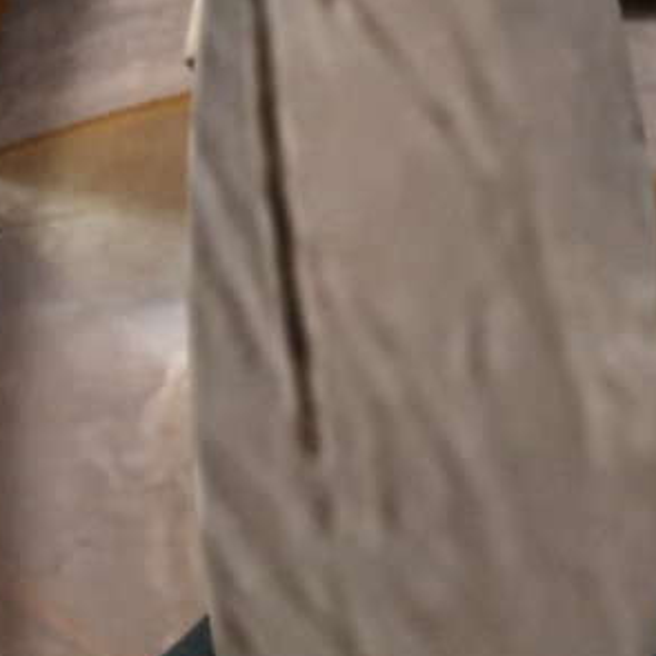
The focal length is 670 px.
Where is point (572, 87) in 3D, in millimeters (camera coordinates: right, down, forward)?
(30, -32, 79)

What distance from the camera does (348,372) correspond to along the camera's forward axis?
0.07 metres

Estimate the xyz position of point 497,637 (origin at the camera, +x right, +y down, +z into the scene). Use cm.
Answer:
(1.7, 3.3, 6.4)

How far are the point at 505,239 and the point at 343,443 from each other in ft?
0.10

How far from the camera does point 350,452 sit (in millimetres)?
71

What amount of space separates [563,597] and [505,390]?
0.078 feet

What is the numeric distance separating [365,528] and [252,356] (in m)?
0.02

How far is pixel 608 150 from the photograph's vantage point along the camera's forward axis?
0.251 feet

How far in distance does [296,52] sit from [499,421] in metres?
0.06

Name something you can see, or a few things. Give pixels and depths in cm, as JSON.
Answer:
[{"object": "grey-brown wood strip", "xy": [441, 219], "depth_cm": 7.6}]

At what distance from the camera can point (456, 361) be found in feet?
0.24

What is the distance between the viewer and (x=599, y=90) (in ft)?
0.26

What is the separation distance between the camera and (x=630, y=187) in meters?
0.07

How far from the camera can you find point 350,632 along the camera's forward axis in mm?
66

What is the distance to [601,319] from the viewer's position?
0.233 ft
